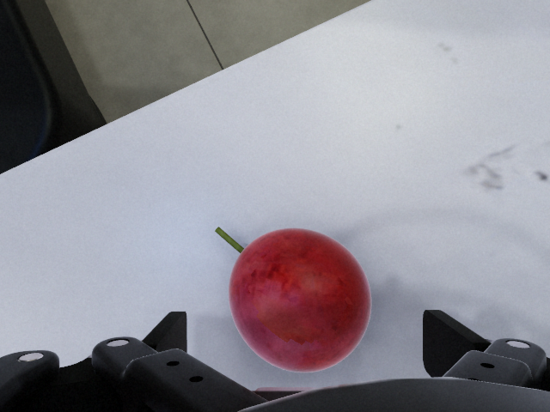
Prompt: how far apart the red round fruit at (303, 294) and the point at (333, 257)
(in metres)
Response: About 0.021 meters.

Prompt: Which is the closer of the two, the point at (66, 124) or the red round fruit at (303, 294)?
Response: The red round fruit at (303, 294) is closest.

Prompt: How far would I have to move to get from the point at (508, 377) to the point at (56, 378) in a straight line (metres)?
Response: About 0.097 meters apart.

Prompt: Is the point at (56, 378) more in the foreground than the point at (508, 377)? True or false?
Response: False.

